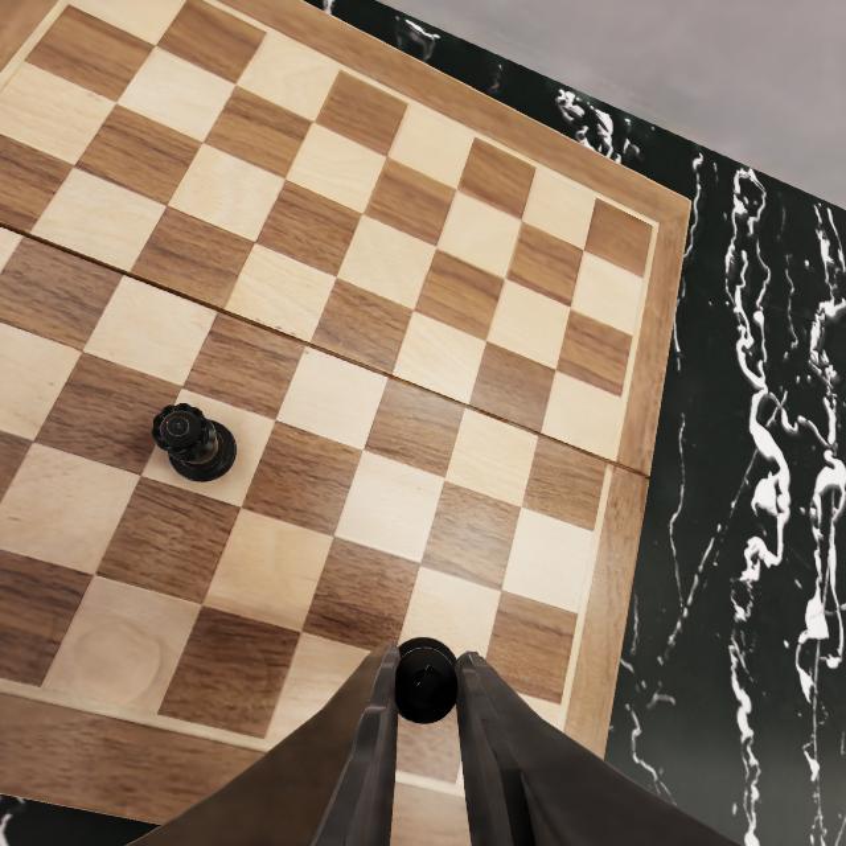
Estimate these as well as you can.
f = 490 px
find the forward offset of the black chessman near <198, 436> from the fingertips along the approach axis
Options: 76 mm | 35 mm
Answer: 35 mm
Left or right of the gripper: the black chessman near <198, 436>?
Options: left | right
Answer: left
